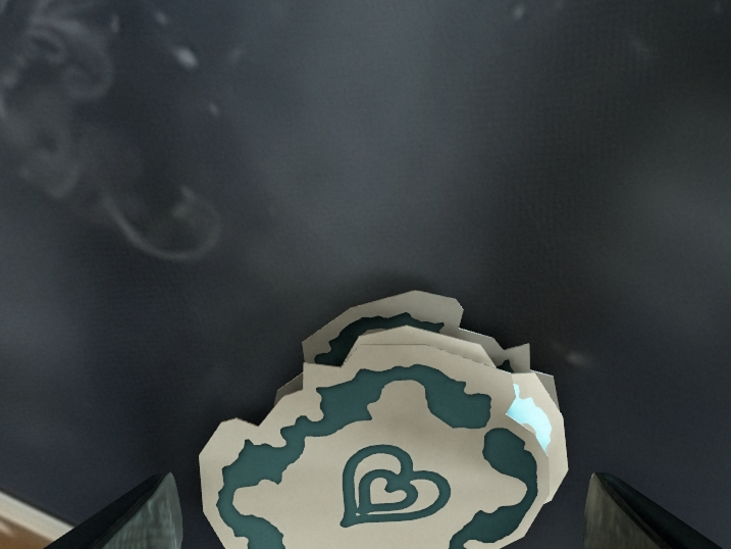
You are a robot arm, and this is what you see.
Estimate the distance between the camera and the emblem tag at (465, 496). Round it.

10 cm

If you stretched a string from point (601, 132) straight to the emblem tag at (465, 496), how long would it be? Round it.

7 cm

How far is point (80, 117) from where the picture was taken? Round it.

8 cm

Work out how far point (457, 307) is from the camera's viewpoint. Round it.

9 cm

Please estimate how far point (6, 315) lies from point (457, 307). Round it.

8 cm

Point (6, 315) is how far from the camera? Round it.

10 cm

